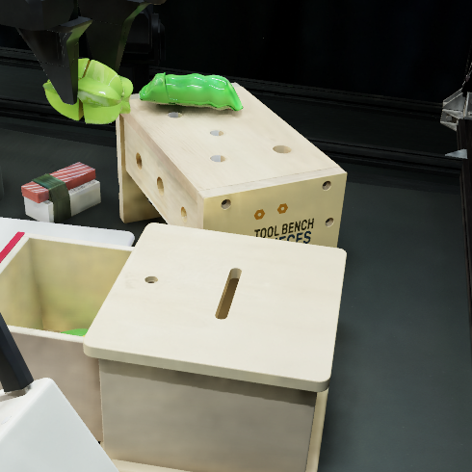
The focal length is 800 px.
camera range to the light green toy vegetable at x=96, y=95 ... 0.605 meters
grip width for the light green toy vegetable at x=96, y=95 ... 0.041 meters
